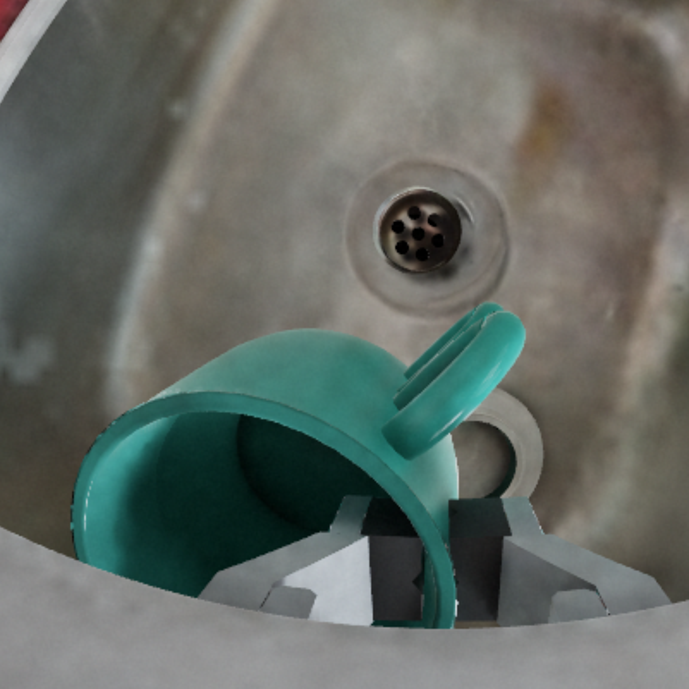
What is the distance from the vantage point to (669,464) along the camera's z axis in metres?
0.200

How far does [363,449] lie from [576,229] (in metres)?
0.230

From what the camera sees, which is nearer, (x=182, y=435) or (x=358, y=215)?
(x=182, y=435)

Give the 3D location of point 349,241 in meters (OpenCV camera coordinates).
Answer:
(0.002, -0.057, 0.258)

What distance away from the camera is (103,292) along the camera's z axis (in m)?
0.234

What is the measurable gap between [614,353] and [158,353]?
261 millimetres

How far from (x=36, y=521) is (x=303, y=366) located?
0.179 m

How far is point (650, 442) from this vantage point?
220 mm

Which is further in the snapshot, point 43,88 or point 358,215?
point 358,215

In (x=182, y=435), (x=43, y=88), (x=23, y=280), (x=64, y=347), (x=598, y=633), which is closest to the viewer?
(x=598, y=633)

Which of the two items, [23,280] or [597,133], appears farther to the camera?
[597,133]

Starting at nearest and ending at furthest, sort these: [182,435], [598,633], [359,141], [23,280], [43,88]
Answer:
[598,633] < [182,435] < [43,88] < [23,280] < [359,141]

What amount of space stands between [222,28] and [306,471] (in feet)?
0.773

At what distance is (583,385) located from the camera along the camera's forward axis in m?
0.245

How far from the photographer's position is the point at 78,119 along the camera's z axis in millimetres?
168

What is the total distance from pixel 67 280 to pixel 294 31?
0.192m

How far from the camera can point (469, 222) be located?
252 millimetres

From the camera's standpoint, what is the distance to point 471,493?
254 mm

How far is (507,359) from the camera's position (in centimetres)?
7.2

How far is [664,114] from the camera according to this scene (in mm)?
225

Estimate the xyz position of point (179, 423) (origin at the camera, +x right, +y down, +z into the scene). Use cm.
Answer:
(-3.9, 1.9, 10.9)

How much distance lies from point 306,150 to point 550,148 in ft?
0.467

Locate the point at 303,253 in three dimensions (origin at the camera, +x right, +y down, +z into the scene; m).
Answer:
(-0.023, -0.049, 0.257)
